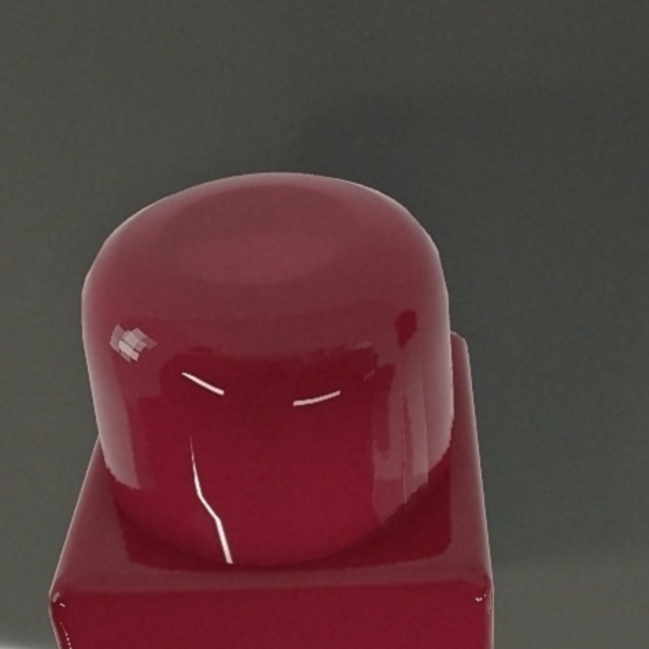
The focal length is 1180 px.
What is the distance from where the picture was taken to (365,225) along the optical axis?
8.4 cm

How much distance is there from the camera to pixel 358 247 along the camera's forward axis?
0.267 feet

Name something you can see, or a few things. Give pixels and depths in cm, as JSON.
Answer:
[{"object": "red block", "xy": [346, 490], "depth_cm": 8.1}]

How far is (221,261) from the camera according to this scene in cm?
8.1

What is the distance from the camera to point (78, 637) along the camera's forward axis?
0.280ft

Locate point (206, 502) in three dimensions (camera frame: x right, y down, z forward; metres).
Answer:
(-0.008, 0.012, 0.081)

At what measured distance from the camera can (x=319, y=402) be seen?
7.7 centimetres

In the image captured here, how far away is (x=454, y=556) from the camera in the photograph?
0.272 ft

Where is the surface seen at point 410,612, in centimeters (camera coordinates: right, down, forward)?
(0.6, 2.0, 8.3)

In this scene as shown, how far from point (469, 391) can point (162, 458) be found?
0.030 m

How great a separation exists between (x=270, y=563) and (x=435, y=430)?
0.049 ft

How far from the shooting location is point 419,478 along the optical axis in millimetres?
86

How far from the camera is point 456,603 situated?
0.082 meters
